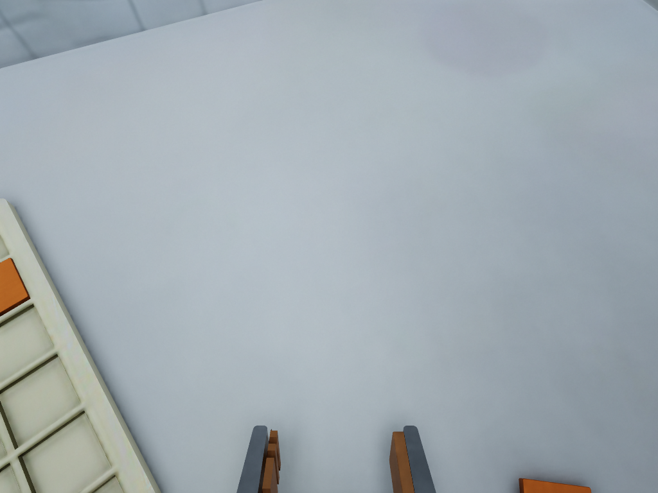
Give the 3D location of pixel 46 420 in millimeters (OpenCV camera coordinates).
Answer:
(-112, 69, 158)

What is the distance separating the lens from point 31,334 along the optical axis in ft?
0.57

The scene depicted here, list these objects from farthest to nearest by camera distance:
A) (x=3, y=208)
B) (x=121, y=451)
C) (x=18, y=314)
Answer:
(x=3, y=208), (x=18, y=314), (x=121, y=451)

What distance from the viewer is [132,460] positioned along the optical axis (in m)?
0.15

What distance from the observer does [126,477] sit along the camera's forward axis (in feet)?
0.48

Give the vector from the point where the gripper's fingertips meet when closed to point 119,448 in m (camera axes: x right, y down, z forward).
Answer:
(-0.081, 0.018, 0.034)

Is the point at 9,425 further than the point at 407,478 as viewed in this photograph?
Yes

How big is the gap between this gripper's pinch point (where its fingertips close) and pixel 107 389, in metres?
0.11

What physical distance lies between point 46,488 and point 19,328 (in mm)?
68

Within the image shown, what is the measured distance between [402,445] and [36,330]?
0.535 feet

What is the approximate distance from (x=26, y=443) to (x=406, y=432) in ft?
0.47

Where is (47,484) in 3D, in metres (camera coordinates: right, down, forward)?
(-0.104, 0.088, 0.148)

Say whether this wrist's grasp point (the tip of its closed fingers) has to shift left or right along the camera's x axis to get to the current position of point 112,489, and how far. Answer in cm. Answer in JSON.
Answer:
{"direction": "left", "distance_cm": 8.2}

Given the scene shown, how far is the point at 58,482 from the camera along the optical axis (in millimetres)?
149

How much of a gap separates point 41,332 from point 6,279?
0.03 meters

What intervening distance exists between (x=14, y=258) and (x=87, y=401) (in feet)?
0.27

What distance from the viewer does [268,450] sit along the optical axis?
107 millimetres

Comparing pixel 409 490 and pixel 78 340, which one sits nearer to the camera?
pixel 409 490

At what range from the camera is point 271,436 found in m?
0.11

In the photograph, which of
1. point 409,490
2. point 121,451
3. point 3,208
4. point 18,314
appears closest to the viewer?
point 409,490

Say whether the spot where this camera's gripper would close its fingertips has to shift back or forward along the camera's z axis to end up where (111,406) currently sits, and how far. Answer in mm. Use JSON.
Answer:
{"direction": "forward", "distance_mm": 42}

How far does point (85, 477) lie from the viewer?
5.88 inches

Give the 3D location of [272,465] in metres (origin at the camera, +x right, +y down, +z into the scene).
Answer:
(-0.015, 0.057, 0.104)

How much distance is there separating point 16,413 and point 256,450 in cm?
11.8

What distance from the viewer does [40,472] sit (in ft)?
0.49

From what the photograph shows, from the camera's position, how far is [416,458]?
10.6cm
